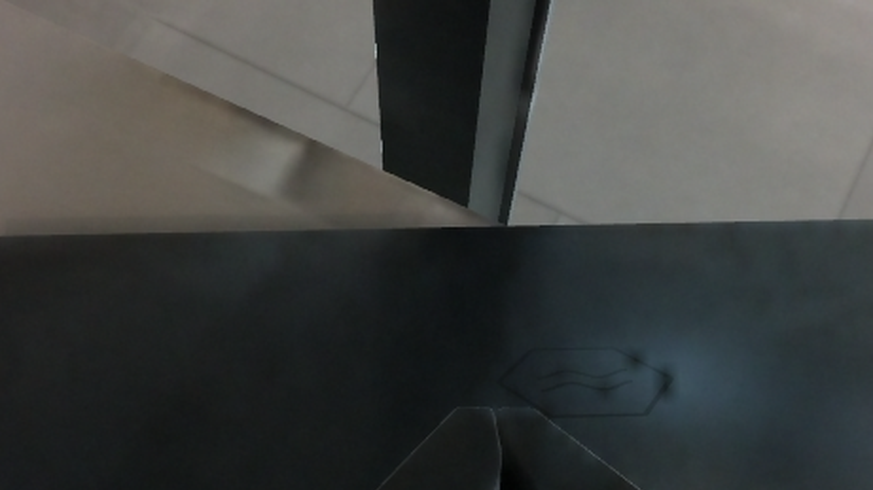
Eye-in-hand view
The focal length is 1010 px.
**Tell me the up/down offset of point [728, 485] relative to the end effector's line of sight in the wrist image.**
2 in down

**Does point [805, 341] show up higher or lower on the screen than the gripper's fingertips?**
higher

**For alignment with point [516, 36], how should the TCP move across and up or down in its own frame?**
1 in right, then 0 in up

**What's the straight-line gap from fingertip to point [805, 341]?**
7 in

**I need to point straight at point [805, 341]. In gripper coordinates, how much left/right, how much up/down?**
3 in right, then 2 in down

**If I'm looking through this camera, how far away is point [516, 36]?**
17 in

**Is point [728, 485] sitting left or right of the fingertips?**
right

